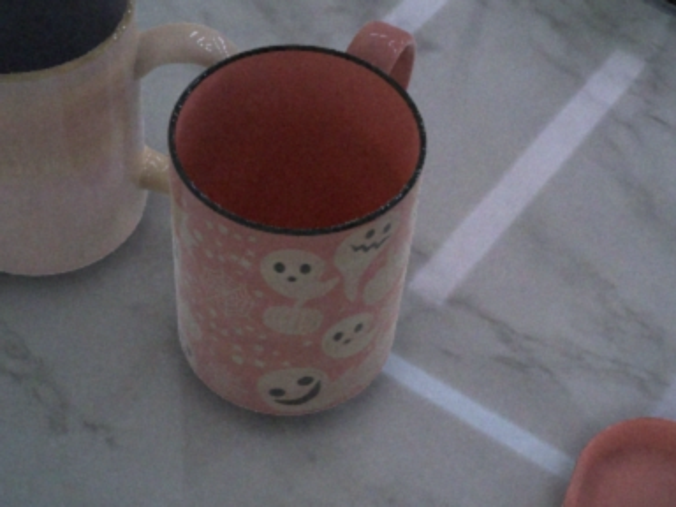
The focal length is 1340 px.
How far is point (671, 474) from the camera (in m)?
0.53
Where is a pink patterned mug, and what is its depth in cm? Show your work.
Pixel: (293, 182)
Edge pixels: (291, 44), (311, 413)
Apparent span = sqrt((311 - 291)^2 + (413 - 44)^2) = 370 px
Real span: about 13.9 cm
Distance from the camera = focal length * real span / apparent span = 1340 * 13.9 / 370 = 50.3 cm
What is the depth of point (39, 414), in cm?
51.1
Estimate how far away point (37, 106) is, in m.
0.47
